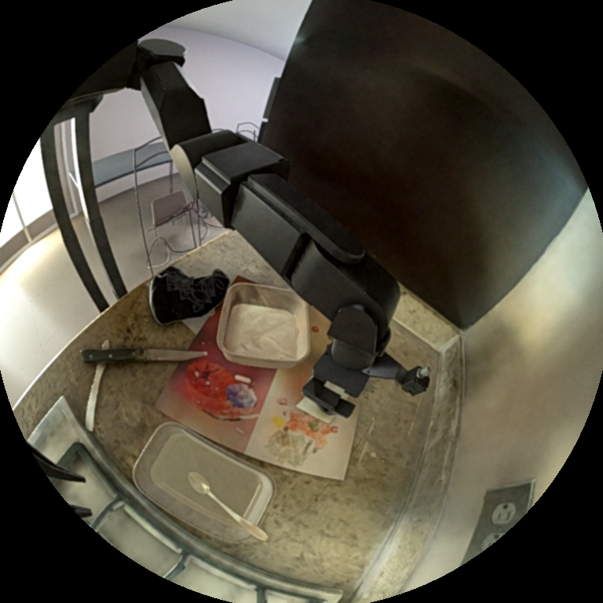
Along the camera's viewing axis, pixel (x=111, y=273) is 513 mm out.
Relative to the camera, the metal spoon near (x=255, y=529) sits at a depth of 129 mm.
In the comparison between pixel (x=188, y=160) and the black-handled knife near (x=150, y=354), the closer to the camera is pixel (x=188, y=160).
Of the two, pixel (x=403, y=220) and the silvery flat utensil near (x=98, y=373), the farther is pixel (x=403, y=220).
